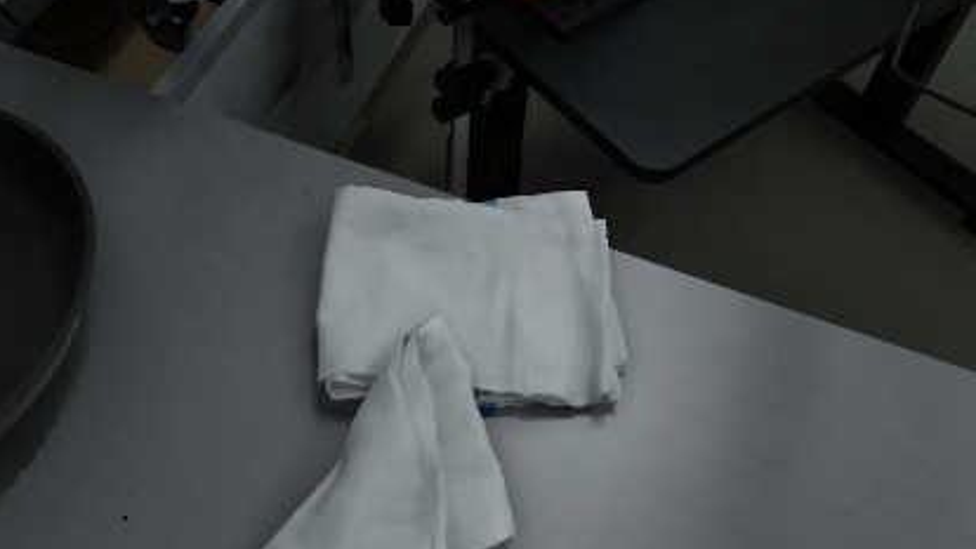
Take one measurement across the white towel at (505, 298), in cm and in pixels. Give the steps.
Physical span ≈ 18.7 cm
Edges: (318, 298), (612, 298)
Span in the image = 612 - 318 = 294 px
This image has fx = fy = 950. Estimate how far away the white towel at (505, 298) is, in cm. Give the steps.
Depth = focal length × physical span / span in the image = 950 × 18.7 / 294 = 60.4 cm
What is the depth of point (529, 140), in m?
1.942
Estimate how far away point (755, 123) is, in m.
0.678
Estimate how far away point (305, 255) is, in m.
0.663
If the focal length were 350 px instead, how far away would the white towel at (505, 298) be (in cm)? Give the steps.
Depth = focal length × physical span / span in the image = 350 × 18.7 / 294 = 22.3 cm
